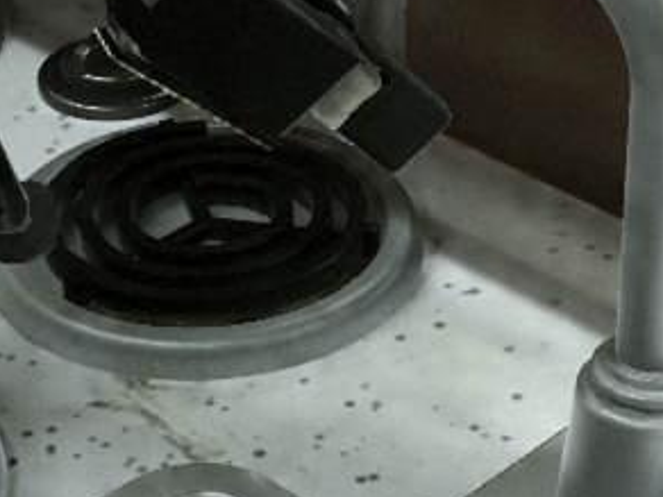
Would you say the surface at <512, 368> sits under 40 cm away from the camera? Answer yes or no. no
Would you say the surface at <455, 341> sits under 130 cm away from the camera? Answer yes or no. yes
Would you say the surface at <205, 175> sits under 180 cm away from the camera? Answer yes or no. yes
